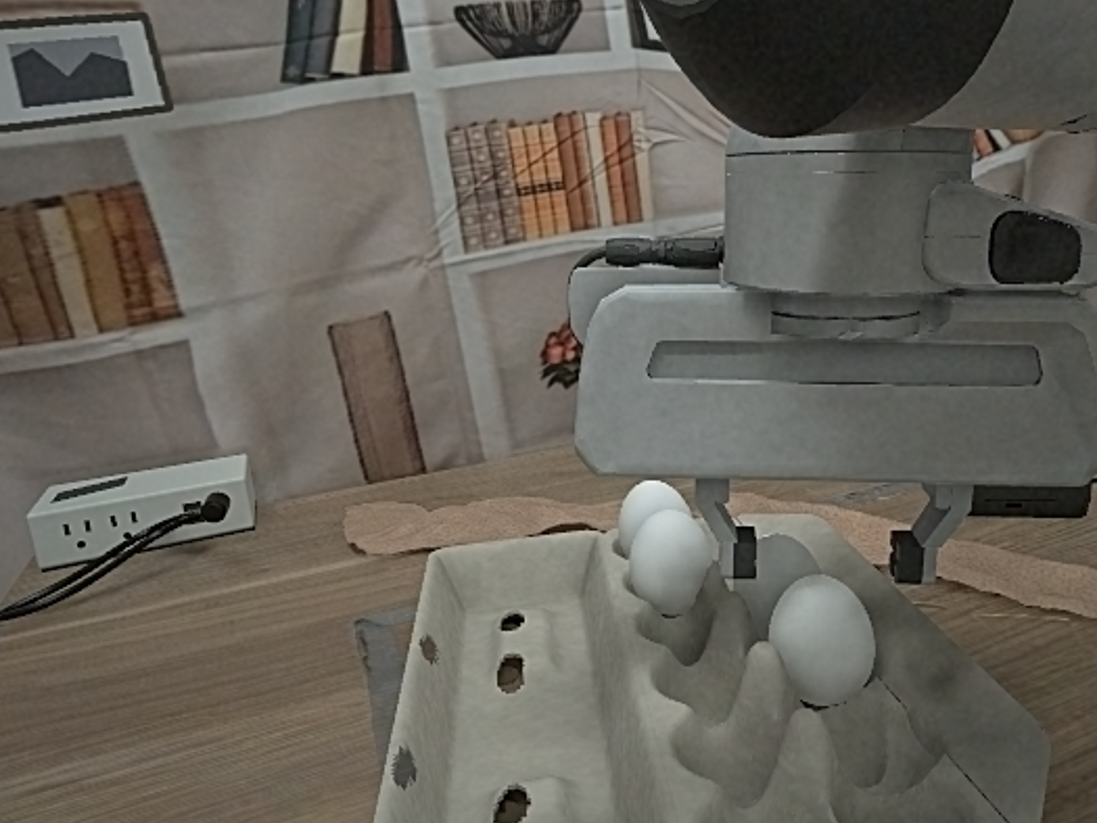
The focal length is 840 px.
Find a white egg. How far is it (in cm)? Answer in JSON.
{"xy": [838, 631], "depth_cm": 33.7}
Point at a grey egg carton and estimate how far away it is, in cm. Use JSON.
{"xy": [686, 740], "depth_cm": 32.9}
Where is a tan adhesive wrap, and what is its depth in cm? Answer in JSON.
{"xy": [1033, 581], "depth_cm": 47.7}
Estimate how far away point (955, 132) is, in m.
0.272
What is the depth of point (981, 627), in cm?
44.3
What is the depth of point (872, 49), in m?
0.154
